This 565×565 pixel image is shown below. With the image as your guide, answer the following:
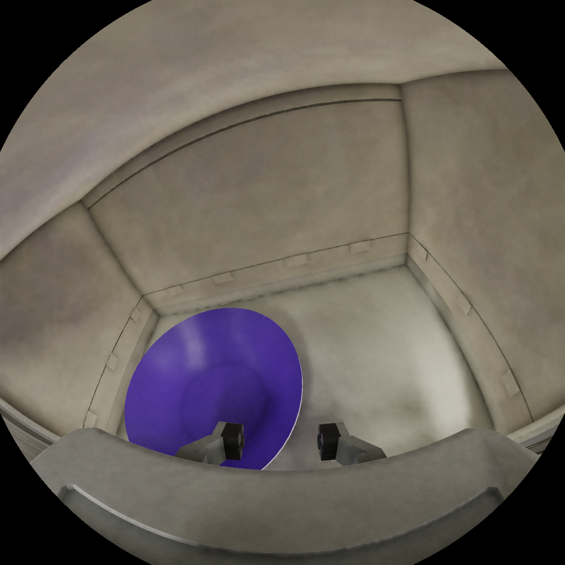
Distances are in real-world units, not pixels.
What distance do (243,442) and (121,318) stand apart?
0.937ft

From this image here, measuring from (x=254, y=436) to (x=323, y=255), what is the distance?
0.768ft

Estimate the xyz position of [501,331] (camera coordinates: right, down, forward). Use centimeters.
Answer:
(18.0, 4.1, 10.7)

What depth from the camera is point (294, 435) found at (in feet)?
0.542

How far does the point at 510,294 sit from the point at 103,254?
477 mm

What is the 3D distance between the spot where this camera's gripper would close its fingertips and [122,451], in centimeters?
8.9

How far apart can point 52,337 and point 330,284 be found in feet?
1.267

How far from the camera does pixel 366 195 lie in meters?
0.232

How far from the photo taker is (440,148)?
0.444 ft

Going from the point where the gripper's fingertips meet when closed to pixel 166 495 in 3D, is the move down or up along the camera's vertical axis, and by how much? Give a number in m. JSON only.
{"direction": "up", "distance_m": 0.022}

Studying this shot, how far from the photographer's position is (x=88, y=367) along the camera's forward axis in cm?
18.2

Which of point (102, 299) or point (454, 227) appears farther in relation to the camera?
point (102, 299)

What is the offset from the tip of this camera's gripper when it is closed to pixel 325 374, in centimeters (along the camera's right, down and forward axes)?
(4.6, 0.6, 10.0)

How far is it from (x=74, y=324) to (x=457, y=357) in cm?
45.7

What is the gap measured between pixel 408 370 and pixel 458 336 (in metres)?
0.073

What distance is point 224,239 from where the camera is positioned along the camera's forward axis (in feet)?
0.880

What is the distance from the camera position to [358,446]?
0.077m

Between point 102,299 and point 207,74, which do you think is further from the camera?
point 102,299

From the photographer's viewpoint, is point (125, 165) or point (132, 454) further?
point (125, 165)

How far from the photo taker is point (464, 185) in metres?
0.123

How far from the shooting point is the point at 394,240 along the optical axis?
272 mm

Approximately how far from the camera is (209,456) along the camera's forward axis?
0.257ft

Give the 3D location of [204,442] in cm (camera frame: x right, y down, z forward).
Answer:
(-3.8, 7.9, 8.0)

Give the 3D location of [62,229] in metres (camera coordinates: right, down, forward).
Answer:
(-0.295, -0.071, 0.172)

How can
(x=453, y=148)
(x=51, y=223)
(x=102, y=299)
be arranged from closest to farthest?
(x=453, y=148), (x=51, y=223), (x=102, y=299)

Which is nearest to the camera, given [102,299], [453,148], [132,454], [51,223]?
[132,454]

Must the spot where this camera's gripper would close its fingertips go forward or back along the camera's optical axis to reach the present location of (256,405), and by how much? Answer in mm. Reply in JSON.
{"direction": "forward", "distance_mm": 87}
